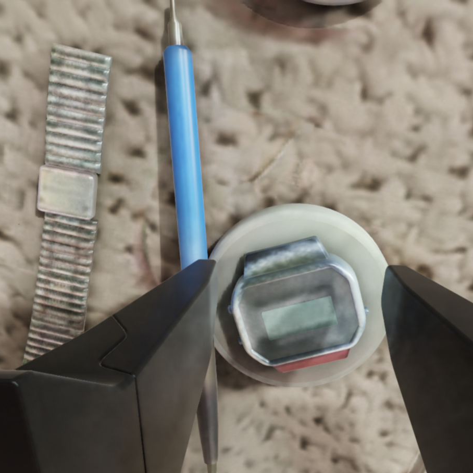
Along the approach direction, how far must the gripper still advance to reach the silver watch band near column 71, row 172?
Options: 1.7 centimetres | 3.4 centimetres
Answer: 3.4 centimetres
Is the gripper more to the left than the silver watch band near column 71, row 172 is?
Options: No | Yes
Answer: No
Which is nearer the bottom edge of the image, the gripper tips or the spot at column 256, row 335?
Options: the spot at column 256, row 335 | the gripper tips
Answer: the spot at column 256, row 335
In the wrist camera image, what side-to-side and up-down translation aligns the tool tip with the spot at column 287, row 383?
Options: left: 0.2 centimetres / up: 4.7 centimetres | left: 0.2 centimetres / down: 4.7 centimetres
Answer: left: 0.2 centimetres / down: 4.7 centimetres
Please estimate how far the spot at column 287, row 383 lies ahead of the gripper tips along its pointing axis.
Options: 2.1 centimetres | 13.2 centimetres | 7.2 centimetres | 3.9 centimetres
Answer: 2.1 centimetres
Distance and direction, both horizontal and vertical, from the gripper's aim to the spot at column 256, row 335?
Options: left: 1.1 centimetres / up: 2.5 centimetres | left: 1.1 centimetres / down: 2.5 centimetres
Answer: left: 1.1 centimetres / down: 2.5 centimetres
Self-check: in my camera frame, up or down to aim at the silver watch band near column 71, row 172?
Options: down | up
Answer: up
